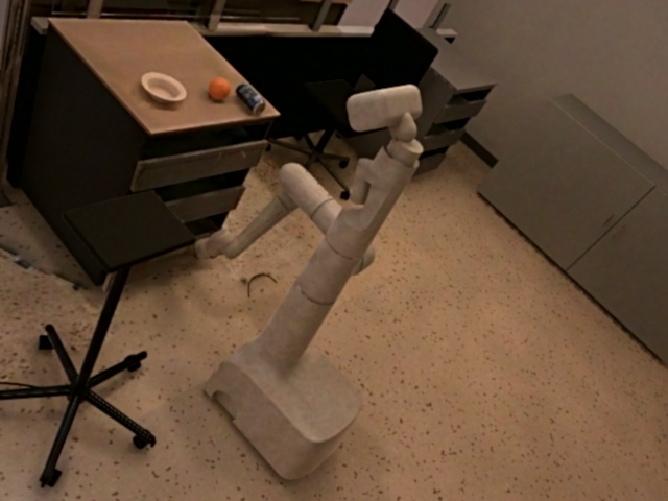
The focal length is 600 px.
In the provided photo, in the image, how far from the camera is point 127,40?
2220mm

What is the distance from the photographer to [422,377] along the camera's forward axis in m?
2.94

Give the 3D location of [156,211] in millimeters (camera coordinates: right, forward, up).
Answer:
(-422, 1413, 93)

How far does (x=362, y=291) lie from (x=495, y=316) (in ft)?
3.08

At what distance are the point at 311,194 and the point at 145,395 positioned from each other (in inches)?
37.60

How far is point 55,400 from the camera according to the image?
2025 millimetres

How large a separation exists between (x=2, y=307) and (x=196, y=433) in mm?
842

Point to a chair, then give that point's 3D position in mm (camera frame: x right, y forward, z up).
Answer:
(394,36), at (346, 3440, 1237)

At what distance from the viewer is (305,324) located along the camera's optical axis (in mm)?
2049

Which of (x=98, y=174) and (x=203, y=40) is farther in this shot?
(x=203, y=40)

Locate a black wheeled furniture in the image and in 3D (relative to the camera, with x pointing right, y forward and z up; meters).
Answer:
[115, 230], at (-0.482, 1.314, 0.045)

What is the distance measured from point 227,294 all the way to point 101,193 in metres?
0.77

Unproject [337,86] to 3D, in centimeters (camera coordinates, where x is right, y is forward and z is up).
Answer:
(2.2, 357.3, 98.5)

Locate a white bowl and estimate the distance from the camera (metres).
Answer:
(163, 85), 2.093 metres

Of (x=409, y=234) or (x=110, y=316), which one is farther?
(x=409, y=234)

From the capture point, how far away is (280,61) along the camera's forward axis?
127.50 inches

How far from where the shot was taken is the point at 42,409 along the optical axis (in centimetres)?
198.3

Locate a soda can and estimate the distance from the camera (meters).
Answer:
[257,101], 2.230 meters

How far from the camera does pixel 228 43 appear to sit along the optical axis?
2.84 m

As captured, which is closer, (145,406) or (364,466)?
(145,406)

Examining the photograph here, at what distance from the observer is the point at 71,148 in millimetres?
2208
